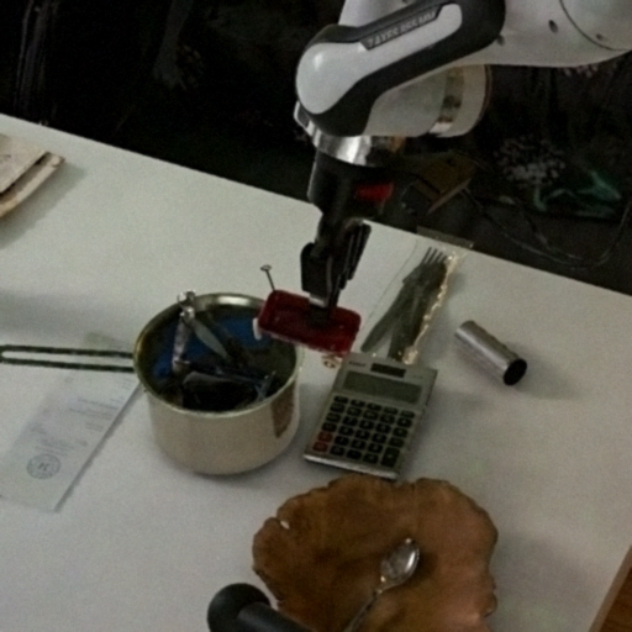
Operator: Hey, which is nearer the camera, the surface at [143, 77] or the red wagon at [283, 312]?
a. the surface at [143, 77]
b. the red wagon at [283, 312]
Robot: b
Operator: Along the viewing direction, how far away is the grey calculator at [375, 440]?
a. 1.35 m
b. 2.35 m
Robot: b
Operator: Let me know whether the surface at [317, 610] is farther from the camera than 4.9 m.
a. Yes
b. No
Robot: b
